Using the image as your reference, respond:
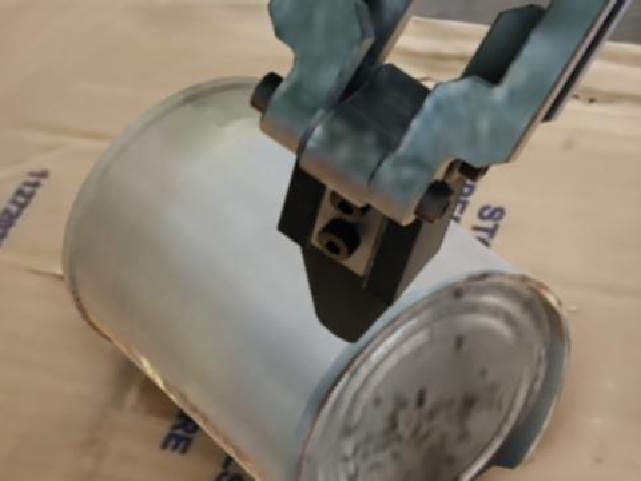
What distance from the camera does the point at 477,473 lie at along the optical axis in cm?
49.6

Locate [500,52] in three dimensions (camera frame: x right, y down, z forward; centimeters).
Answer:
(2.3, -2.4, 27.6)

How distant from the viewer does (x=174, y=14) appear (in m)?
0.635

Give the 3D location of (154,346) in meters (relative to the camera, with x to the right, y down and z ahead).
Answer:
(-0.038, 0.024, 0.490)

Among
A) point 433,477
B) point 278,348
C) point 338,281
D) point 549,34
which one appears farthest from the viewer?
point 433,477

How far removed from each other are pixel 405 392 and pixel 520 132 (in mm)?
207

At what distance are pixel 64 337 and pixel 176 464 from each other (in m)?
0.055

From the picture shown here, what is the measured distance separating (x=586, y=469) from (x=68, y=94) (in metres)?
0.204

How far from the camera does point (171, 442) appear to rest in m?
0.521

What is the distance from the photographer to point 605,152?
56.3 centimetres

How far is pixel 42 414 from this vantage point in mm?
534

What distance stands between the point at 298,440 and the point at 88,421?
0.097 metres

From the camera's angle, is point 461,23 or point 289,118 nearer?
point 289,118

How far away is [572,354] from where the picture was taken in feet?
1.698

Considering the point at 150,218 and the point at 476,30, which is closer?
the point at 150,218

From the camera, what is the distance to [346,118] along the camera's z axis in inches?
10.65

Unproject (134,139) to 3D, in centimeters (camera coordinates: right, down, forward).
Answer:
(-4.3, -2.3, 50.2)

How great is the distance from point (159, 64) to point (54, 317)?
9.7 centimetres

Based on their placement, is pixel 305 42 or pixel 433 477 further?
pixel 433 477

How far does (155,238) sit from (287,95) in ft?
0.722

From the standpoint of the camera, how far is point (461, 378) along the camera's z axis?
0.475m

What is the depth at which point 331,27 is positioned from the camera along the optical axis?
0.270 m

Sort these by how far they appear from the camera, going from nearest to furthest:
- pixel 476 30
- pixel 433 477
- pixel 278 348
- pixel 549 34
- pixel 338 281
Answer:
pixel 549 34, pixel 338 281, pixel 278 348, pixel 433 477, pixel 476 30
